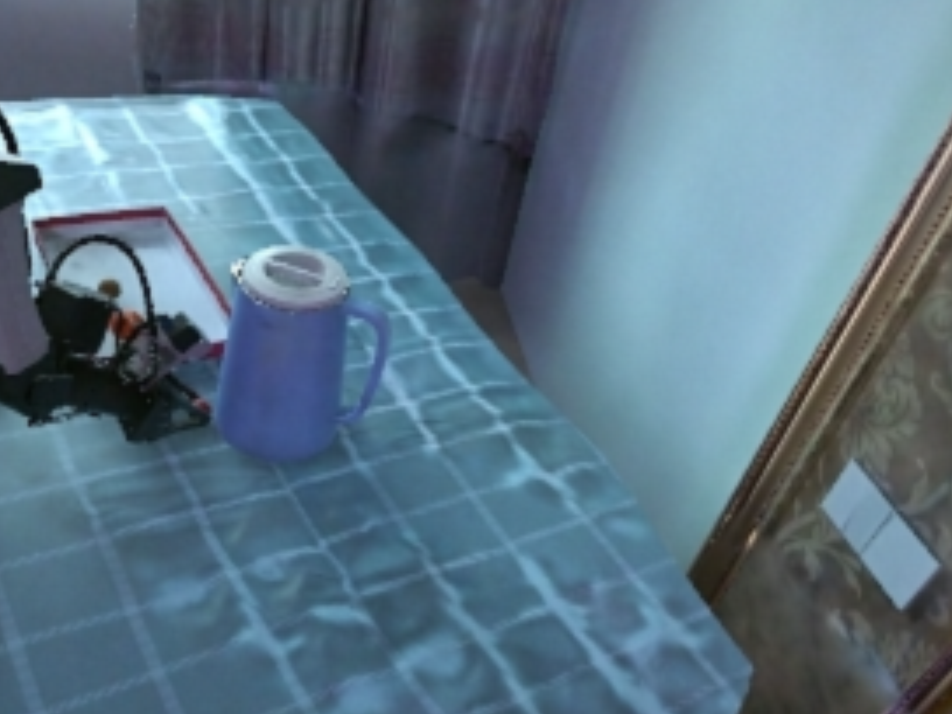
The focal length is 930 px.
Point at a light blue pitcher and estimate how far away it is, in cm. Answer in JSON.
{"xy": [292, 327], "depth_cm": 99.1}
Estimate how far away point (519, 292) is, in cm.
240.0
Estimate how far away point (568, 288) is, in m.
2.074
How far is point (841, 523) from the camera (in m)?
1.182
